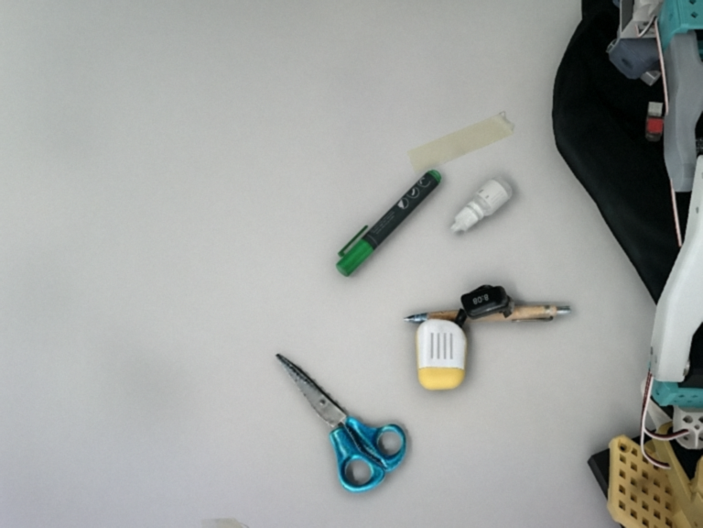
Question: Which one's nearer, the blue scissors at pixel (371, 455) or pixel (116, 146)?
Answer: The blue scissors at pixel (371, 455).

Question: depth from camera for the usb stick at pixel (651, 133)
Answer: Roughly 71.0 centimeters.

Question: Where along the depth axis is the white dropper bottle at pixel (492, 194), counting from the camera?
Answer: Roughly 69.2 centimeters.

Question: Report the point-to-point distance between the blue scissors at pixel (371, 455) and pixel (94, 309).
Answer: Roughly 27.2 centimeters.

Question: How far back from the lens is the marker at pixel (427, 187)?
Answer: Roughly 71.1 centimeters.

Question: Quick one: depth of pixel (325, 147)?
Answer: Roughly 75.8 centimeters.

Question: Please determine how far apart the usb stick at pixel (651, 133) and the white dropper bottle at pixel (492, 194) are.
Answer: Roughly 15.5 centimeters.

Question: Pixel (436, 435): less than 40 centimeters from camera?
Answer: No.

